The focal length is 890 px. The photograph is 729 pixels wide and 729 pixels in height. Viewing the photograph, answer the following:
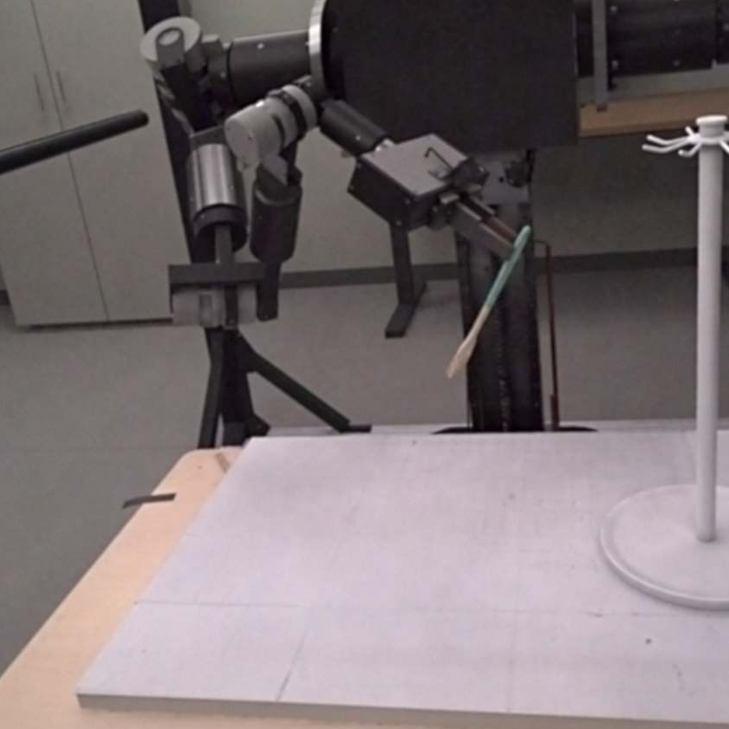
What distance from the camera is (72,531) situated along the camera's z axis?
234.7 cm

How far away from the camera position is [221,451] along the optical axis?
4.247ft

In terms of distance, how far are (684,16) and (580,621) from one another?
0.812 metres

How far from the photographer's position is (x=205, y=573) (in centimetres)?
97.5

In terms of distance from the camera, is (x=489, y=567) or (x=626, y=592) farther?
(x=489, y=567)

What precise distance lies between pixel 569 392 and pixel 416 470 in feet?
5.640

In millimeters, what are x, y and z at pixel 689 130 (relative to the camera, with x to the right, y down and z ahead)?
(294, -212, 794)

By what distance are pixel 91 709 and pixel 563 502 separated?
535mm

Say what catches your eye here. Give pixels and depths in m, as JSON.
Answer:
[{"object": "green-handled kitchen utensil", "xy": [471, 338], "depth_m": 0.985}]

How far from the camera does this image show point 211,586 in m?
0.951

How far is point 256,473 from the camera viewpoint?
3.848 ft

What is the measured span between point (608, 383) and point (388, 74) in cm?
173.7

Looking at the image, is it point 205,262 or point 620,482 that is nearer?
point 620,482

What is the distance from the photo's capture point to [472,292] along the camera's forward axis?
1.661 meters

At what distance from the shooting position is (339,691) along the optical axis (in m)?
0.781

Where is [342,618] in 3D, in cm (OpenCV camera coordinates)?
(-2.1, 24.7, 87.3)

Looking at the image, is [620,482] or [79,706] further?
[620,482]

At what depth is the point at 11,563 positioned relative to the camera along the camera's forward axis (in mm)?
2240
